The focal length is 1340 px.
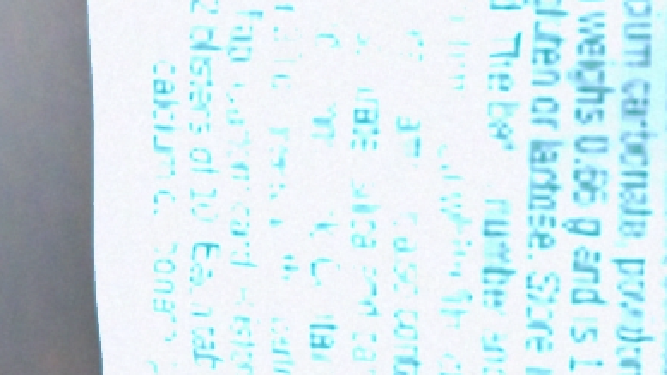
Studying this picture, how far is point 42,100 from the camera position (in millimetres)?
110

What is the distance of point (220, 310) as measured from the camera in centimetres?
7.5

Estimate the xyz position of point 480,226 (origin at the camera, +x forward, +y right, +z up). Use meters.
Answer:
(0.069, 0.008, -0.002)

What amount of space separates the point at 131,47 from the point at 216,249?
0.012 m

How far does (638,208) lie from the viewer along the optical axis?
6.7cm

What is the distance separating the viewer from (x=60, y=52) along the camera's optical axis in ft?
0.357

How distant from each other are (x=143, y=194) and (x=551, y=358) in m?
0.025

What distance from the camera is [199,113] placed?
0.241 ft

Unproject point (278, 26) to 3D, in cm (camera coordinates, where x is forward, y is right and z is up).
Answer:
(7.2, -0.3, 0.9)

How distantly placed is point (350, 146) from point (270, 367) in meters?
0.013

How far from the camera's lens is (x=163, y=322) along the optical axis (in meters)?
0.076

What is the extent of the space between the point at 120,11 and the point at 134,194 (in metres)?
0.010

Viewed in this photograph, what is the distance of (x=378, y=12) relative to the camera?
0.070 m

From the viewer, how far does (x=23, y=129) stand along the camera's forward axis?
4.35 inches

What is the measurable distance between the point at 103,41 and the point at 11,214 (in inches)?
1.59

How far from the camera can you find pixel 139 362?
0.253 feet

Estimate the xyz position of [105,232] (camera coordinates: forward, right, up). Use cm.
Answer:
(7.7, -1.3, -0.3)

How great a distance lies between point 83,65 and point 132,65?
35 mm
